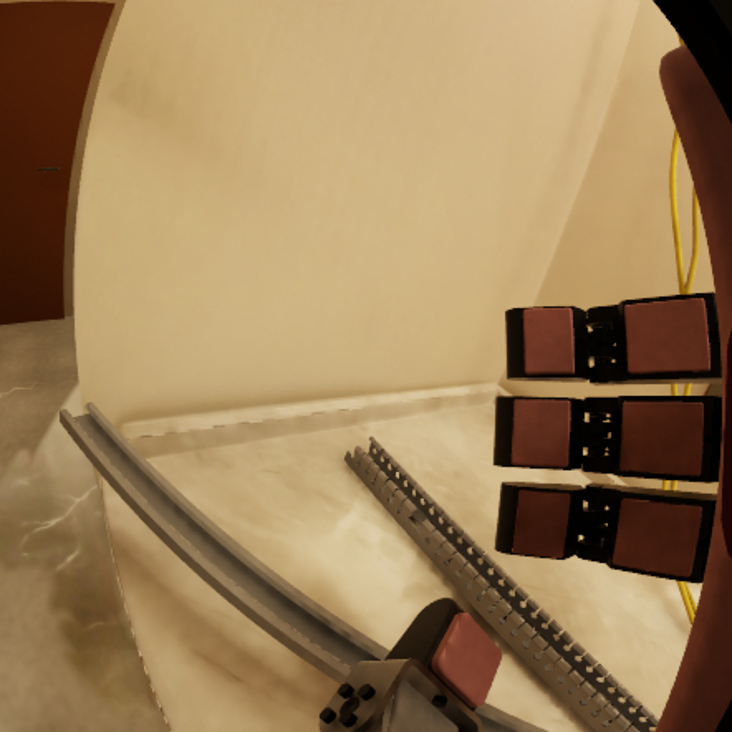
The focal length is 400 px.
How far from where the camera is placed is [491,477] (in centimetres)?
36.5

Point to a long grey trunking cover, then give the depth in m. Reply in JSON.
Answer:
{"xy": [115, 459], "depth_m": 0.183}

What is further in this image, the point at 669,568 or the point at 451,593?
the point at 451,593

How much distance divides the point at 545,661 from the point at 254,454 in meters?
0.259

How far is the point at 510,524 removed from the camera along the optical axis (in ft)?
0.424

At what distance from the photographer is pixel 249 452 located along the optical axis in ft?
1.013

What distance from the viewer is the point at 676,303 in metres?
0.101

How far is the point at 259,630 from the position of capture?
0.583ft

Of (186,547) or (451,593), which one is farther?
(451,593)

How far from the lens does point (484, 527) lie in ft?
0.978

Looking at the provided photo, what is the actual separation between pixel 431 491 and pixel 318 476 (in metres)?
0.097

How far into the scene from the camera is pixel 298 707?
14.2 cm

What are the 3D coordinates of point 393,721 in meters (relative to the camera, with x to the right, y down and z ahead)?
(0.004, 0.074, 0.061)

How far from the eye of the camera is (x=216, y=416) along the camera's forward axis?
0.305 m

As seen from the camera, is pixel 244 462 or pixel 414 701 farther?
pixel 244 462

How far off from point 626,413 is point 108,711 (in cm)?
118.9

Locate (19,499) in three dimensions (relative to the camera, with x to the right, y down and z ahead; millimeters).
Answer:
(-1270, 423, 1017)

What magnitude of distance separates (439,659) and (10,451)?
73.45 inches
